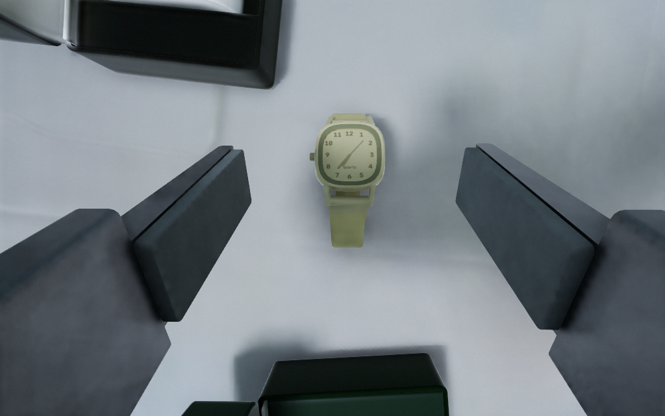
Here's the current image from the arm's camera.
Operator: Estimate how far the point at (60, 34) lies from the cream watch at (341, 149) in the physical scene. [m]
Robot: 0.159
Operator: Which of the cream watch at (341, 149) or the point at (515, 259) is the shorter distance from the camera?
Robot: point at (515, 259)
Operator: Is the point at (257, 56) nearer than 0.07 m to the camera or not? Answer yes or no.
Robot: no
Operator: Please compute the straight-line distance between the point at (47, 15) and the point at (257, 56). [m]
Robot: 0.110
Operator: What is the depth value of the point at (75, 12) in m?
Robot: 0.163
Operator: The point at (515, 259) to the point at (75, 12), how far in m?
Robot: 0.228
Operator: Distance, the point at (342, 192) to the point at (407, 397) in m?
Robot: 0.121
